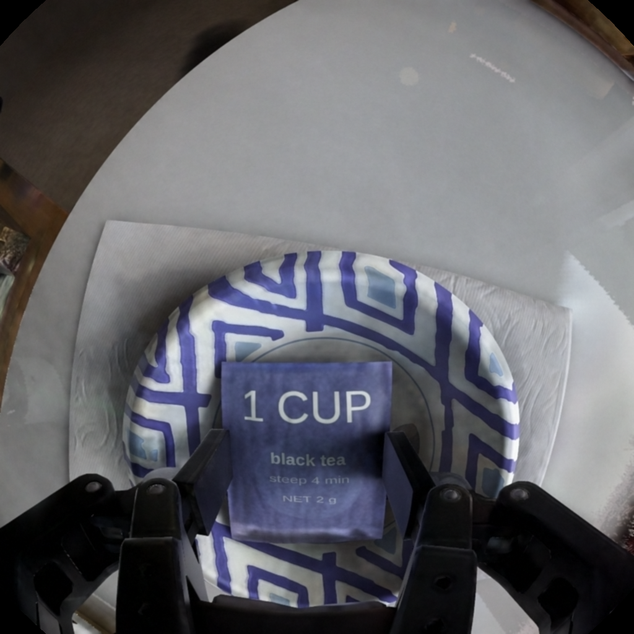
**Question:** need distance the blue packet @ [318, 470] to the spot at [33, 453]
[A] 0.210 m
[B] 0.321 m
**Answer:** [A] 0.210 m

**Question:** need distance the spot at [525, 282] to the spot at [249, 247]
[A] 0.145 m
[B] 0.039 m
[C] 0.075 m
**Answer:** [A] 0.145 m

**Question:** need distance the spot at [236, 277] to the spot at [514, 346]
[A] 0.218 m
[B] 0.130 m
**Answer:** [B] 0.130 m

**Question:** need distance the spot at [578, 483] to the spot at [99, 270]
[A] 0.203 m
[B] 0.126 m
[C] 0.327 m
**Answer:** [C] 0.327 m

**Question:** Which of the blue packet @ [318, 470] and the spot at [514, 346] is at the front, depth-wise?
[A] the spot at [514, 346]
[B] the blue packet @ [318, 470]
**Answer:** [B] the blue packet @ [318, 470]

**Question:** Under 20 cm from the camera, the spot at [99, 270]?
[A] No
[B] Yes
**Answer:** [B] Yes

